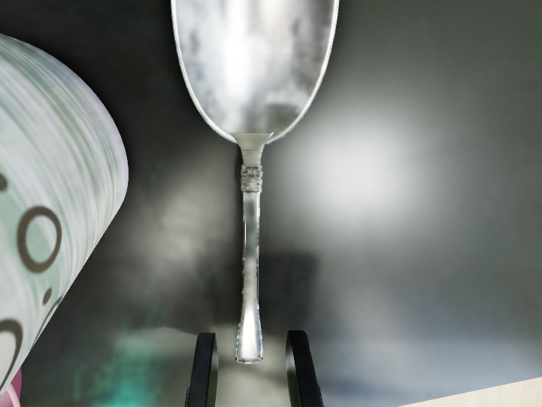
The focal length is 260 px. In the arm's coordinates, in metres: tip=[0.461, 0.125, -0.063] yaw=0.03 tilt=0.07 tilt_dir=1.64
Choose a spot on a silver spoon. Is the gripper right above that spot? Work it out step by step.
Silver spoon: at (271, 7)
Going straight down, the gripper lands at: (252, 331)
Error right in the picture ≈ 0.002 m
Error up in the picture ≈ 0.110 m
Picture right, in the arm's axes = (cos(yaw), sin(yaw)) = (cos(0.03), sin(0.03)) = (1.000, 0.030)
Picture up, in the arm's axes = (-sin(yaw), cos(yaw)) = (-0.030, 1.000)
Move = error right · picture right + error up · picture up = 0.002 · (1.000, 0.030) + 0.110 · (-0.030, 1.000) = (-0.001, 0.110) m
New position = tip + move = (0.461, 0.125) + (-0.001, 0.110) = (0.460, 0.235) m
Distance to move = √((-0.001)² + 0.110²) = 0.110 m
Lined up (within 0.02 m)? 0.110 ≥ 0.02, so no
